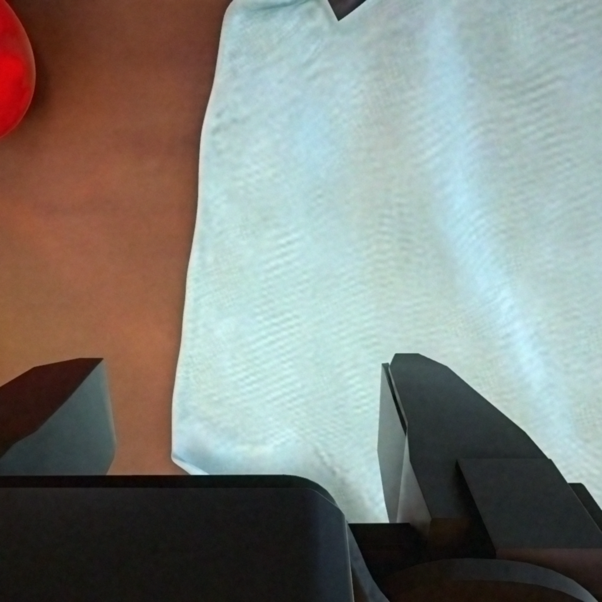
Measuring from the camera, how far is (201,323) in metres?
0.15

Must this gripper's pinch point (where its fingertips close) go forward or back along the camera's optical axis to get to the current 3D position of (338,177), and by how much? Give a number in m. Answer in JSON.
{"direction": "forward", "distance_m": 0.044}

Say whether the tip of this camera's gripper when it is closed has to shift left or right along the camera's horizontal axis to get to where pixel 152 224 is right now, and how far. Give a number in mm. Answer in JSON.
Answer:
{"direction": "left", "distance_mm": 36}

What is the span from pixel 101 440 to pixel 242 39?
107mm

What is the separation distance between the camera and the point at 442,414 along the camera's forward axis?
2.79 inches

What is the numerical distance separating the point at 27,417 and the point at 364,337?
102 millimetres

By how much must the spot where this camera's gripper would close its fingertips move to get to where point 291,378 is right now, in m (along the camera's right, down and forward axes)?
(0.008, 0.008, 0.059)

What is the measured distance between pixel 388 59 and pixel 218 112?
0.159 ft

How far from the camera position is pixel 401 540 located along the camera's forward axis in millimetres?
59

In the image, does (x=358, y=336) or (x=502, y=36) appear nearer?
(x=502, y=36)

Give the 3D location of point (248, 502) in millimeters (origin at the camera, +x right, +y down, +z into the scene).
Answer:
(-3, 10, 25)

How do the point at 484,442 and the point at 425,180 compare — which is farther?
the point at 425,180

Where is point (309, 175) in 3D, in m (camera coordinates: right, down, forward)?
(0.002, -0.037, 0.141)

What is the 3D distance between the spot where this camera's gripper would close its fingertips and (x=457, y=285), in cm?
7.6

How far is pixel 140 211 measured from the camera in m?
0.15

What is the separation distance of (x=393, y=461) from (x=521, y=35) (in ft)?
0.38

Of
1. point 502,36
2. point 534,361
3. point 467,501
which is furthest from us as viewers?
point 534,361

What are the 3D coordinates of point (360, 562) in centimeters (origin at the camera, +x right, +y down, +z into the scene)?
(0.3, 1.5, 2.9)

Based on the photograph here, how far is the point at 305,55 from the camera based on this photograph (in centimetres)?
13.2

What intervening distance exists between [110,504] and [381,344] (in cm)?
13.3

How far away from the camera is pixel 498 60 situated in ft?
0.43

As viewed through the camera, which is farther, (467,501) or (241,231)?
(241,231)

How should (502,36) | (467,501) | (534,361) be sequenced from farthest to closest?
(534,361), (502,36), (467,501)

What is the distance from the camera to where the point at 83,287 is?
0.524ft

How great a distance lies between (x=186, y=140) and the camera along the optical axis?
146mm

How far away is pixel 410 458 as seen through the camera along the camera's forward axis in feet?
0.20

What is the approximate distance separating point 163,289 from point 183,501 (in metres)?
0.14
